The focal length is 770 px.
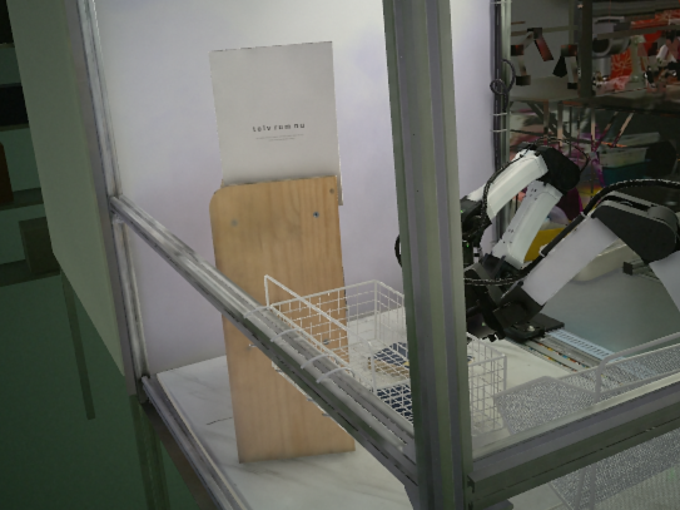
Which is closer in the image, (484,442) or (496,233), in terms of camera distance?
(484,442)

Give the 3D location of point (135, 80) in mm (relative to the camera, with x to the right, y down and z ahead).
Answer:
(-417, -355, 1561)

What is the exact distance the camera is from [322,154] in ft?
3.868

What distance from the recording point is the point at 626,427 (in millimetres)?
613

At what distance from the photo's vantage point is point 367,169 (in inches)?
72.88

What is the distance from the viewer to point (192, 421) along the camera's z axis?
1.455 meters

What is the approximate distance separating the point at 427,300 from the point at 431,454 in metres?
0.118

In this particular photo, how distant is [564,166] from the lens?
1.681 metres

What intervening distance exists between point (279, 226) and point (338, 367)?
485 millimetres

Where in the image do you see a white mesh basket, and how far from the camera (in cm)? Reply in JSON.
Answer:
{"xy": [594, 493], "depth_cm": 68.0}

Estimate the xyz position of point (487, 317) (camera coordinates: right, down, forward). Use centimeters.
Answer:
(25.7, 10.9, 135.7)

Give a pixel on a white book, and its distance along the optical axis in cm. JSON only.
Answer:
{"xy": [283, 84], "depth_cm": 114.5}

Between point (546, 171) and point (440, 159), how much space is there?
1.256 meters

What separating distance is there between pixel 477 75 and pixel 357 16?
38.1 centimetres

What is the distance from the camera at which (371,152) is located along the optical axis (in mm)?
1847

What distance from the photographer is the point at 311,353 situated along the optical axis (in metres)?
0.775

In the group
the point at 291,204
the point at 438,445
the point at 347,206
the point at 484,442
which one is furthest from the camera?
the point at 347,206

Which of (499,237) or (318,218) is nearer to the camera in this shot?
(318,218)

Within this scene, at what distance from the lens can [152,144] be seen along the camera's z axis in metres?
1.607
